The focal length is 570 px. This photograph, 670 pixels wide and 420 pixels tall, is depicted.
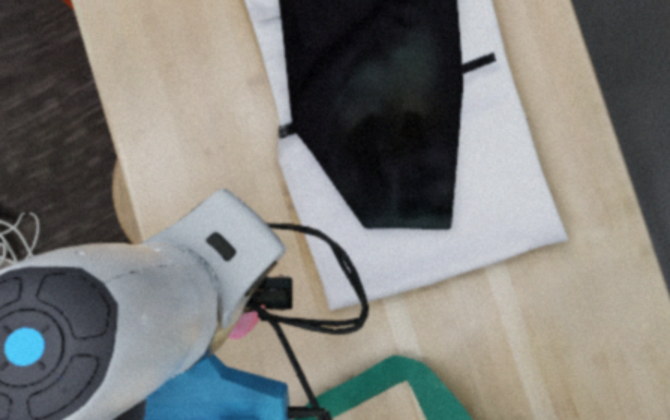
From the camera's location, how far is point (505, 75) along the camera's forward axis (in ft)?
2.236

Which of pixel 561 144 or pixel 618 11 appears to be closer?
pixel 561 144

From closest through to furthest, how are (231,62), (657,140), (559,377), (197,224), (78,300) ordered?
(78,300) → (197,224) → (559,377) → (231,62) → (657,140)

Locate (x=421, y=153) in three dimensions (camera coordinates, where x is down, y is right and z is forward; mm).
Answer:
(-67, 104, 674)

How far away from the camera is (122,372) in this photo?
0.259m

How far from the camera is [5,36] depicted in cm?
184.6

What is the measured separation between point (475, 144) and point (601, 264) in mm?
212

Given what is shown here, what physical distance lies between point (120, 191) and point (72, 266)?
85.0 cm

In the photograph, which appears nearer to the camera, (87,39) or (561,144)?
(561,144)

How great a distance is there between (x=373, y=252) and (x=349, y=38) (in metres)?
0.256

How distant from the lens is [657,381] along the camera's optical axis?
0.658 metres

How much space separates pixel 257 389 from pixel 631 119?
1611 mm

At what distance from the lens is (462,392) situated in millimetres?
680

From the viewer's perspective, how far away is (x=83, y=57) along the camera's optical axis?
5.971 feet

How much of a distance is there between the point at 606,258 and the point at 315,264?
355 mm

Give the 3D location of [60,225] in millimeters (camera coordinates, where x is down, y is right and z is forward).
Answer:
(49, -828, 1805)

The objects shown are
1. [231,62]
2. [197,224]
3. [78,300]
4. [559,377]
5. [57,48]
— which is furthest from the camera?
[57,48]

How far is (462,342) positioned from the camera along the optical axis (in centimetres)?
68.4

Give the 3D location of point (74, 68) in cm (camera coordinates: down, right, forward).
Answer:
(-43.3, -79.2, 182.1)

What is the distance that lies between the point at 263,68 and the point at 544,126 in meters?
0.358

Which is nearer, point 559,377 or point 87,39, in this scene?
point 559,377

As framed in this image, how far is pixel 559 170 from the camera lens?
26.93 inches

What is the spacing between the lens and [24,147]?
1826 mm
